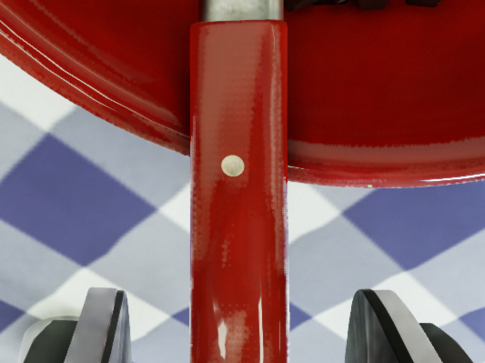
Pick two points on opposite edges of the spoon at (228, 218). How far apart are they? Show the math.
Physical size ≈ 1.5 cm
Endpoints: (190, 218), (288, 218)
Apparent size = 288 − 190 = 98 px
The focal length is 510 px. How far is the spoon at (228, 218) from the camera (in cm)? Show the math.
Distance from the camera = focal length × physical size ÷ apparent size = 510 × 1.5 ÷ 98 = 7.8 cm
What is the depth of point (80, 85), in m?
0.074
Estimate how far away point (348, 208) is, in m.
0.169
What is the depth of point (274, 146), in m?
0.073
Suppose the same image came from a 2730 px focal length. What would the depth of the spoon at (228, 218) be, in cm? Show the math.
Distance from the camera = focal length × physical size ÷ apparent size = 2730 × 1.5 ÷ 98 = 41.8 cm
